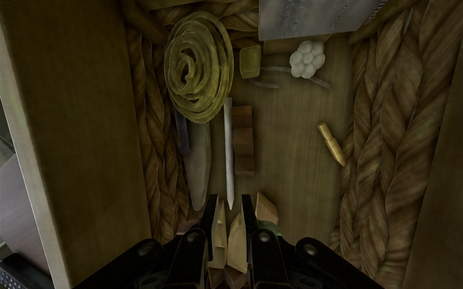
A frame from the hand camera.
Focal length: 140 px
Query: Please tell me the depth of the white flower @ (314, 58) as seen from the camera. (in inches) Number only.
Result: 4.4
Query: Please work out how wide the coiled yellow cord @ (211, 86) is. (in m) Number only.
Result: 0.048
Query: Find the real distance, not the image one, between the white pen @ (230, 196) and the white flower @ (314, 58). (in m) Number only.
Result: 0.154
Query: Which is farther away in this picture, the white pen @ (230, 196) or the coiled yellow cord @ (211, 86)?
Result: white pen
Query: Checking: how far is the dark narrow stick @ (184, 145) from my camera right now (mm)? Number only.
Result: 136
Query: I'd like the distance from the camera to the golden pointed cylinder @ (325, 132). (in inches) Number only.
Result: 5.1
